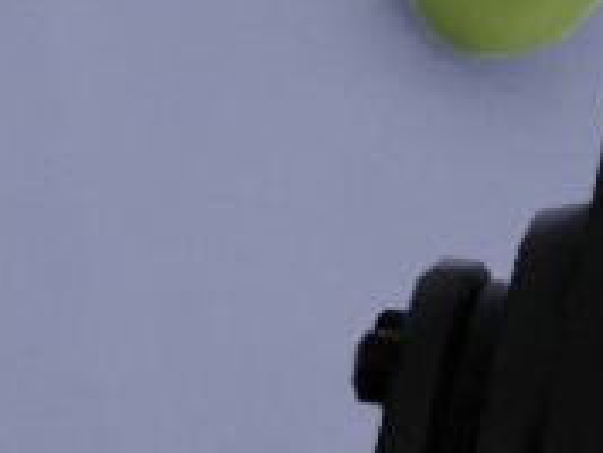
The spot at (x=420, y=359) — depth?

Depth: 331 mm.

The spot at (x=430, y=393) is how far from the spot at (x=509, y=338)?

Somewhere around 5 mm.

Can you tell me whether the spot at (x=567, y=352) or the spot at (x=468, y=8) is closer to the camera?

That's the spot at (x=567, y=352).

Between the spot at (x=591, y=260) and the spot at (x=546, y=219), how far is it?

~9 mm

how far away is the spot at (x=591, y=260) from the camera in this shot

The camera is 330 mm from the spot at (x=591, y=260).

